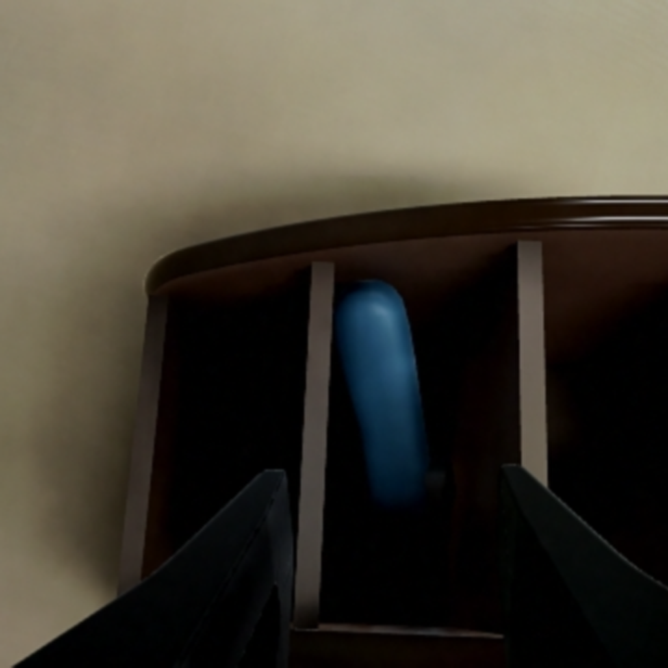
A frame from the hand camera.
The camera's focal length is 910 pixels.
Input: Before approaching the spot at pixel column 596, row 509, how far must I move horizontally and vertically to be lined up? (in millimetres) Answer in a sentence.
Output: Pointing the fingers straight at the spot at pixel column 596, row 509 calls for a shift of 69 mm right and 120 mm down.
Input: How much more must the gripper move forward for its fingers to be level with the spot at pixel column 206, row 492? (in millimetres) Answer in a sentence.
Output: In the gripper's forward direction, the gap from the tips to the spot at pixel column 206, row 492 measures 139 mm.
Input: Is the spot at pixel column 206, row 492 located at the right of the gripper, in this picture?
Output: No.
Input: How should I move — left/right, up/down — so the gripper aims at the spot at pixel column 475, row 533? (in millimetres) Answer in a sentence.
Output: The lateral and vertical move bringing the gripper in line with the spot at pixel column 475, row 533 is 24 mm right and 90 mm down.
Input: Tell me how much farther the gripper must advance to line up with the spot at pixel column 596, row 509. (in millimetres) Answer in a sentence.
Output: Along the gripper's pointing direction, the spot at pixel column 596, row 509 lies ahead of the fingertips by 143 mm.
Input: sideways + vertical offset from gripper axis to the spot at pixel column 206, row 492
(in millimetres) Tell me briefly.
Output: You'd move 57 mm left and 111 mm down.
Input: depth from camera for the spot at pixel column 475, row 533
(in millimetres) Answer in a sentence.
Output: The spot at pixel column 475, row 533 lies at roughly 246 mm from the camera.
